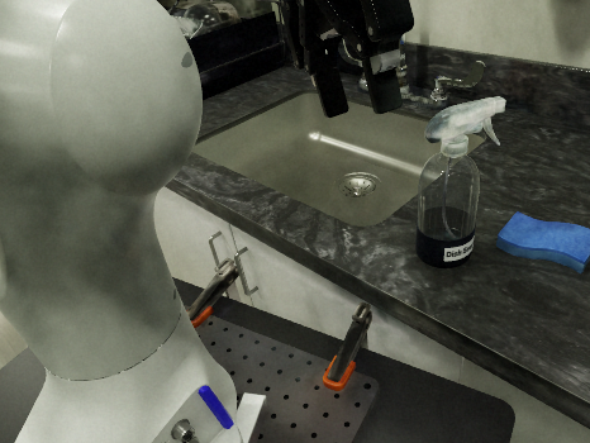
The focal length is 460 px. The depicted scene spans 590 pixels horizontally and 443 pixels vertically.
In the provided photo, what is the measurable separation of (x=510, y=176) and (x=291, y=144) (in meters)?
0.629

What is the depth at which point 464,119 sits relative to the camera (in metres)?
0.495

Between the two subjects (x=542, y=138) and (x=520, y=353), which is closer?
(x=520, y=353)

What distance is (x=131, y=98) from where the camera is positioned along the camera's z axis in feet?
0.644

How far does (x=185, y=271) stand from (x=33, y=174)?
1.017 meters

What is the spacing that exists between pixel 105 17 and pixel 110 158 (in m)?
0.055

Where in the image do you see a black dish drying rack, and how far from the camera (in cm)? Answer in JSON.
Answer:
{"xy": [214, 55], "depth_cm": 123.4}

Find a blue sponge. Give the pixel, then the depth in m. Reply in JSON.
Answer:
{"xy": [552, 243], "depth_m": 0.576}

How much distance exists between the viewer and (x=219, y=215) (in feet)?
2.749

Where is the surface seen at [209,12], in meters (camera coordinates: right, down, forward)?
(-0.227, -0.568, 1.310)

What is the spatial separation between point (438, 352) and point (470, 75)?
0.611m

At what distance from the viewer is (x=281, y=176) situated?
1.149 meters

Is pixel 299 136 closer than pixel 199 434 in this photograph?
No

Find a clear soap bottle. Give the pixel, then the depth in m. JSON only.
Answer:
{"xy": [453, 189], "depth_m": 0.524}

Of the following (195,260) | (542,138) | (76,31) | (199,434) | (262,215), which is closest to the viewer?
(76,31)

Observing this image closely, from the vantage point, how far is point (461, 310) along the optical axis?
536 millimetres

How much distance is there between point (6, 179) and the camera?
21.2 cm

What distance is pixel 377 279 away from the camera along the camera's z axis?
1.973 ft

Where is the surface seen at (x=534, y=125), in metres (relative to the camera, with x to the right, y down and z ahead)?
(0.480, -0.190, 0.887)

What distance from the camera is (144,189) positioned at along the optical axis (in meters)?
0.229
